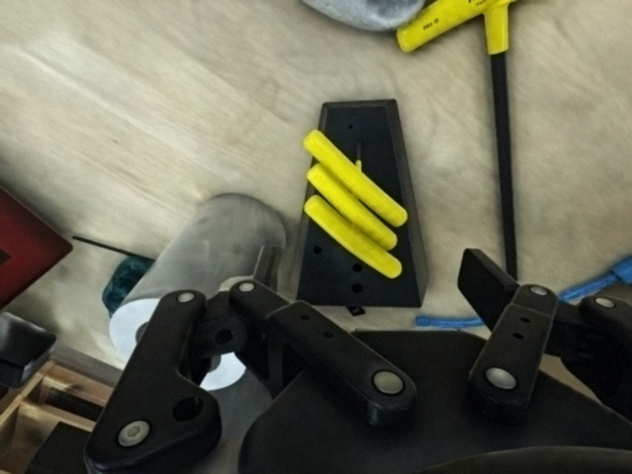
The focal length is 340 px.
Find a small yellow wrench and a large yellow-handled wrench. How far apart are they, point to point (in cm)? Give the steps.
Small yellow wrench: pixel (387, 262), depth ≈ 21.6 cm
Large yellow-handled wrench: pixel (420, 30), depth ≈ 23.3 cm
Difference across the image ≈ 16.1 cm
Depth difference = 23.3 − 21.6 = 1.7 cm
Straight-line distance = √(difference across the image² + depth difference²) = √(16.1² + 1.7²) = 16.2 cm
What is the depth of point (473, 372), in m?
0.073
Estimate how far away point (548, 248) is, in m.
0.335
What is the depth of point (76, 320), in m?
0.482
